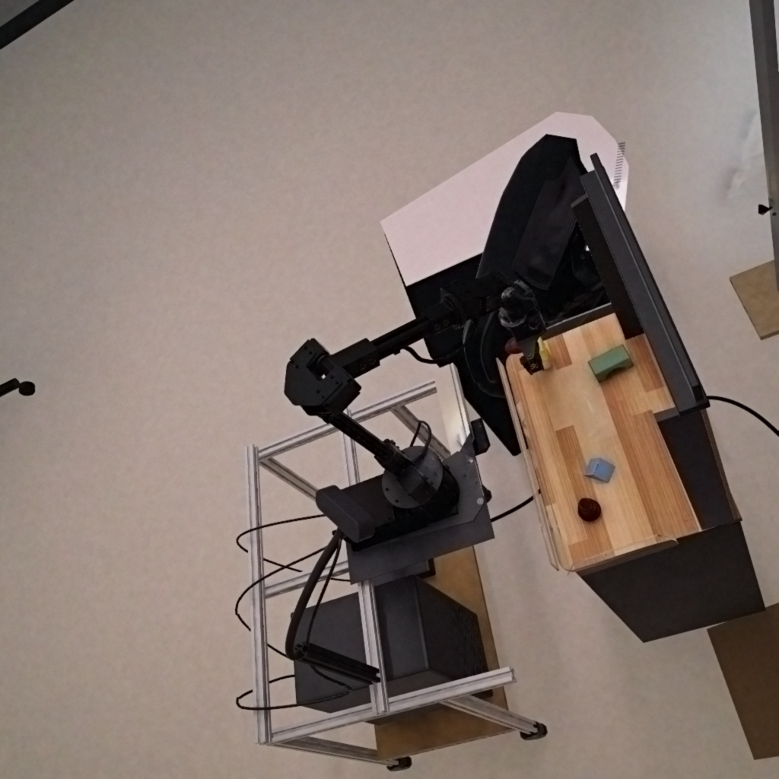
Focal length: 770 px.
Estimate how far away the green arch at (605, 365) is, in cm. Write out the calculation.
Real span ≈ 6.1 cm
Edge pixels: (592, 372), (628, 354)
Span in the image = sqrt((628 - 592)^2 + (372 - 354)^2) = 40 px
Distance from the camera = focal length * real span / span in the image = 770 * 6.1 / 40 = 117.4 cm
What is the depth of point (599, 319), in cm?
128.1
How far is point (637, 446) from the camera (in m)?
1.149
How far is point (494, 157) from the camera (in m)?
1.640
